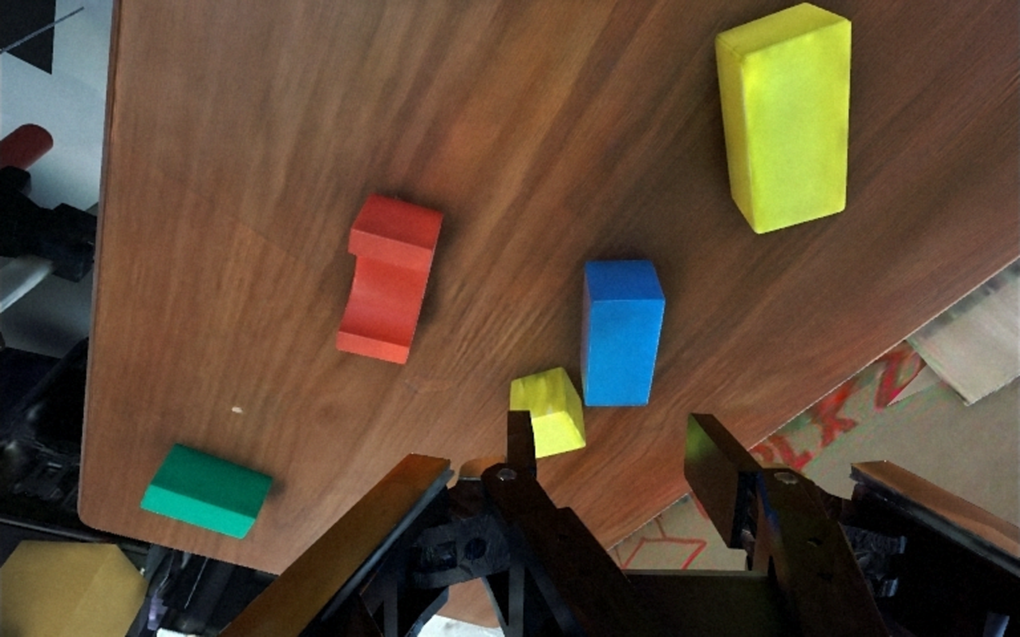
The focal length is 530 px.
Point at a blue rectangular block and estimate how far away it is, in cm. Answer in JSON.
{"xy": [631, 340], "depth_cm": 21.3}
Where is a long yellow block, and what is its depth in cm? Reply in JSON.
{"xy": [774, 86], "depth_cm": 15.1}
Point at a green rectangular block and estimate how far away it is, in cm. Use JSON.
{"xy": [195, 474], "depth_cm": 30.4}
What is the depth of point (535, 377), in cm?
26.3
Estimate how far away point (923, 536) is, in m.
0.100
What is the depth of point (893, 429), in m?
0.262
